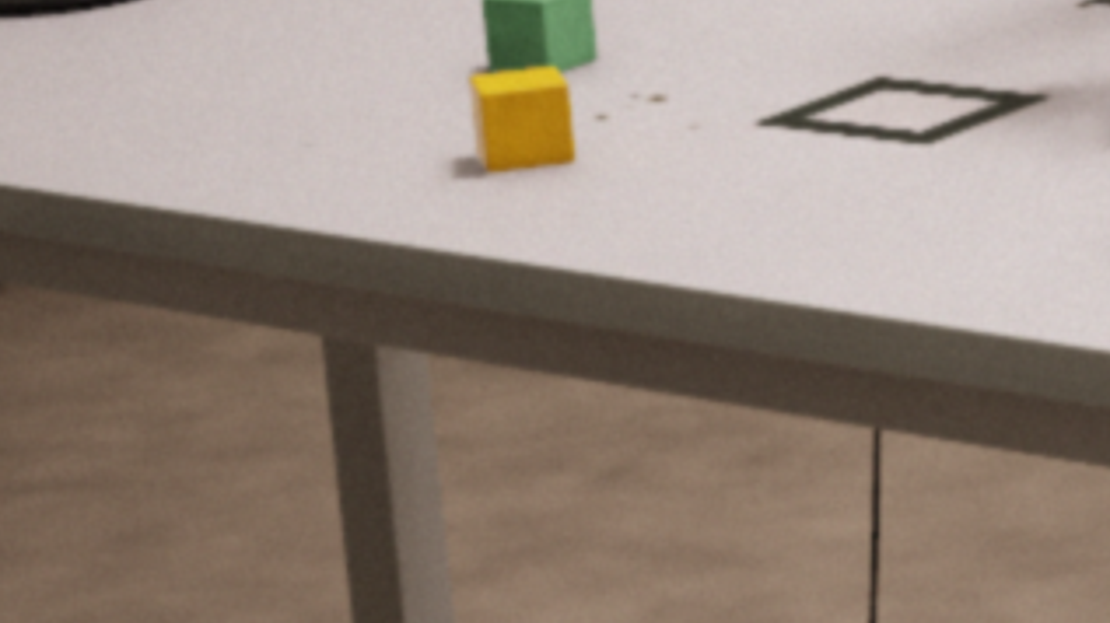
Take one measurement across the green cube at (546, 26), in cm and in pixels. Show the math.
Physical size: about 5.6 cm
Edges: (484, 26), (595, 26)
Size in pixels = 595 - 484 = 111 px
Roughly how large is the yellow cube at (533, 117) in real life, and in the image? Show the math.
Physical size: about 4.6 cm
Edges: (473, 125), (570, 113)
Size in pixels = sqrt((570 - 473)^2 + (125 - 113)^2) = 98 px
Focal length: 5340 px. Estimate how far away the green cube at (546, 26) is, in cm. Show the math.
Depth = focal length * physical size / size in pixels = 5340 * 5.6 / 111 = 269.4 cm
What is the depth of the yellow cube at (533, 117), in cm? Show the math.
Depth = focal length * physical size / size in pixels = 5340 * 4.6 / 98 = 250.7 cm
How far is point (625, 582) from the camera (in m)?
4.26
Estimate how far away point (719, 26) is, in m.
2.76
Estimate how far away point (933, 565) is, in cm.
424.9
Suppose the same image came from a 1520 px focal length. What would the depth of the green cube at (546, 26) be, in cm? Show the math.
Depth = focal length * physical size / size in pixels = 1520 * 5.6 / 111 = 76.7 cm
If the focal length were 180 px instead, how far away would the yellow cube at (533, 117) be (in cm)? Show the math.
Depth = focal length * physical size / size in pixels = 180 * 4.6 / 98 = 8.4 cm
